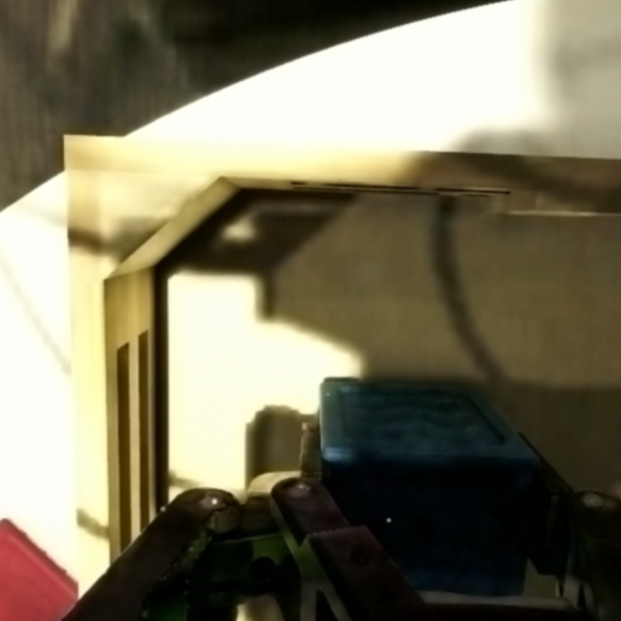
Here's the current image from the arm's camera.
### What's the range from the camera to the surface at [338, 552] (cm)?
8.7

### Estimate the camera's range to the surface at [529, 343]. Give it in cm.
19.3

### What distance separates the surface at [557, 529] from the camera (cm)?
12.3

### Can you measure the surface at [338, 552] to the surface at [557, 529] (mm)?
64

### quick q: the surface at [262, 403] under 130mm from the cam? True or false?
false

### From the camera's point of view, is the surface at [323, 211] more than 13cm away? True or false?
true

